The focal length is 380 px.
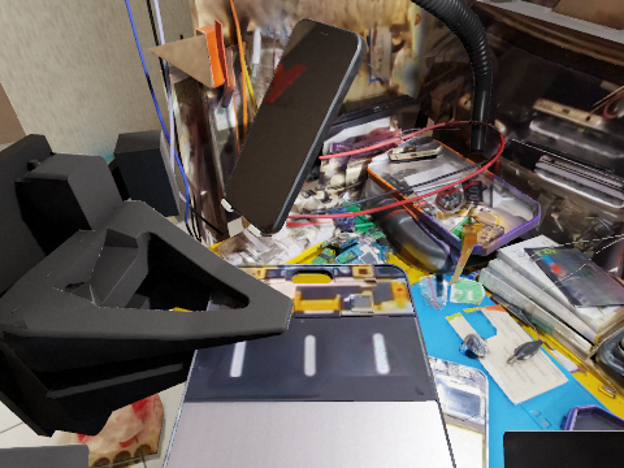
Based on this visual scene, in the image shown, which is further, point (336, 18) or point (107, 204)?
point (336, 18)

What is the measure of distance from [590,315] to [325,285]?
0.254 meters

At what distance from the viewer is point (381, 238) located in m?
0.403

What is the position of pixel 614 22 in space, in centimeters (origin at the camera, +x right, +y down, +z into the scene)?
(24.7, -17.2, 31.2)

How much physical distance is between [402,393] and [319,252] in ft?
0.966

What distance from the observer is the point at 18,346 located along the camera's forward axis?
10.9cm

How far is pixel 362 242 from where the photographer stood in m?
0.397

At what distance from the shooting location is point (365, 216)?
1.401 feet

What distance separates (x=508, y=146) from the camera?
391 mm

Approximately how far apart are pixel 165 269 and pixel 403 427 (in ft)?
0.372

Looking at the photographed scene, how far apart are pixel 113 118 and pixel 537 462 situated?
1.425 m

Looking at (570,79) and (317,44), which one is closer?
(317,44)

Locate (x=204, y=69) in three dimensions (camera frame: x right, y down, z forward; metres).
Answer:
(-0.094, -0.145, 0.342)

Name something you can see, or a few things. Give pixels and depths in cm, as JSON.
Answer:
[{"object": "parts tray", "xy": [507, 211], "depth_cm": 36.6}, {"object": "black phone", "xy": [293, 142], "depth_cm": 31.5}]

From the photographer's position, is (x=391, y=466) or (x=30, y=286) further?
(x=30, y=286)

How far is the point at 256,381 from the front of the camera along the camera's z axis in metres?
0.116

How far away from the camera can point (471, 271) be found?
0.381 m

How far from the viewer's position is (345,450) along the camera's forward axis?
10.0 centimetres
